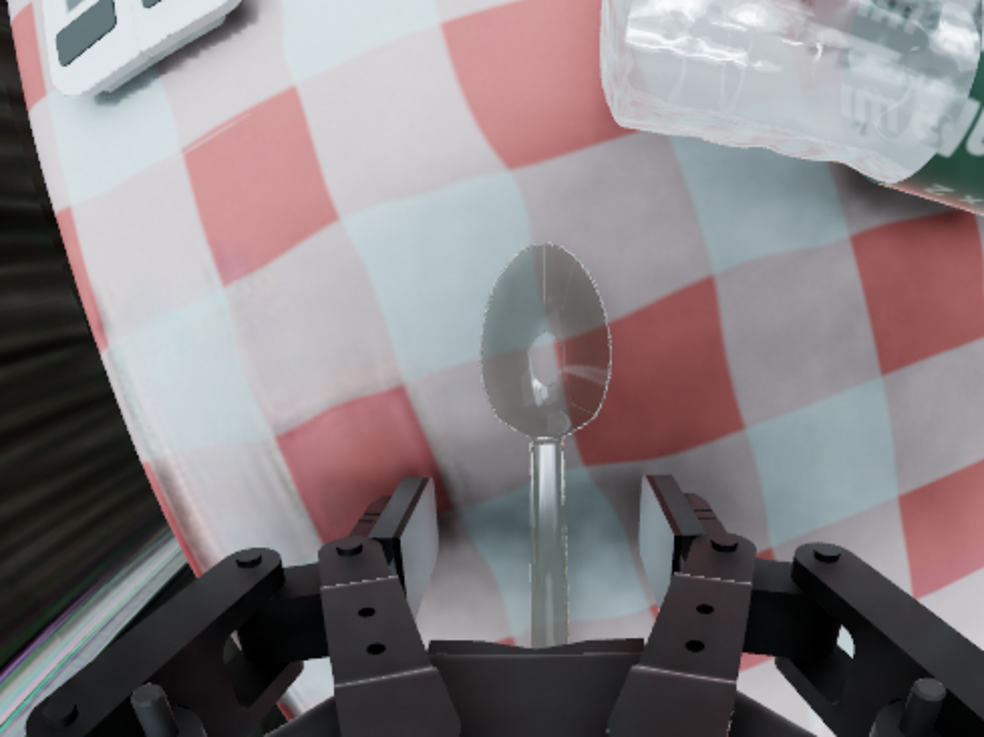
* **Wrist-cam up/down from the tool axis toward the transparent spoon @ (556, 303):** Up
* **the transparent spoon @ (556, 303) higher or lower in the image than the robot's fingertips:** Higher
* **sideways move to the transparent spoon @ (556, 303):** Right: 0.2 inches
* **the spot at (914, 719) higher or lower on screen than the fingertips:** Lower
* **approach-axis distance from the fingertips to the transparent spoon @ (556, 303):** 0.3 inches
